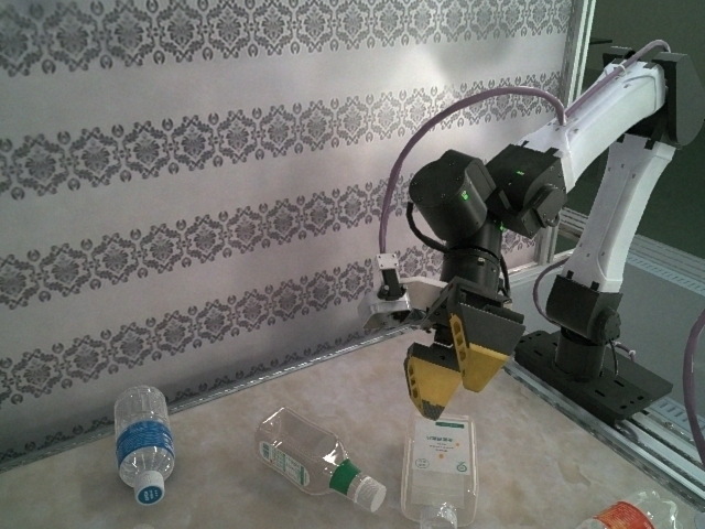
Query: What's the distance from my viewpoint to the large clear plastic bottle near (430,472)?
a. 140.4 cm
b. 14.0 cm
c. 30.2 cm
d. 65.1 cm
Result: d.
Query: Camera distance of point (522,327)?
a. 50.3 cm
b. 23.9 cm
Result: a.
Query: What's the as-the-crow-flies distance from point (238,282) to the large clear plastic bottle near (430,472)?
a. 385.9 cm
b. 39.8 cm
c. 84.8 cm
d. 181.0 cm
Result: b.
